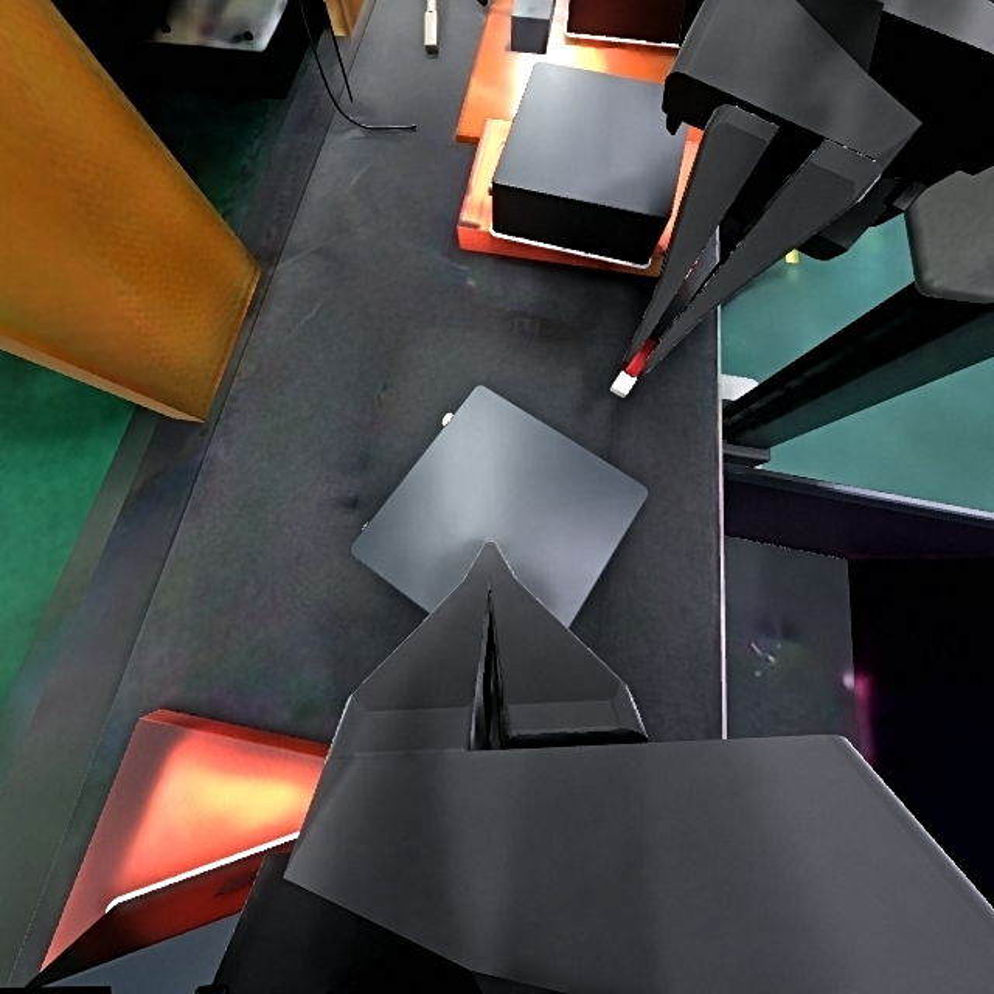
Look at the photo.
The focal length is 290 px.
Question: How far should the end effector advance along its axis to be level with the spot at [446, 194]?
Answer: About 21.5 cm.

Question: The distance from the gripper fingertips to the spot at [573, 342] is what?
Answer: About 15.4 cm.

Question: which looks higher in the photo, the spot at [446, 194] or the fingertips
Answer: The spot at [446, 194].

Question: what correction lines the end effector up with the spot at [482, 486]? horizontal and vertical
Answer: Left by 0.3 cm and up by 1.3 cm.

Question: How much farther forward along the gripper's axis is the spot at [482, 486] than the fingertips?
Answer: About 3.3 cm.

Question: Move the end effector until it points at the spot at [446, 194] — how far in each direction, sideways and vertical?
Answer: Left by 2.9 cm and up by 16.4 cm.

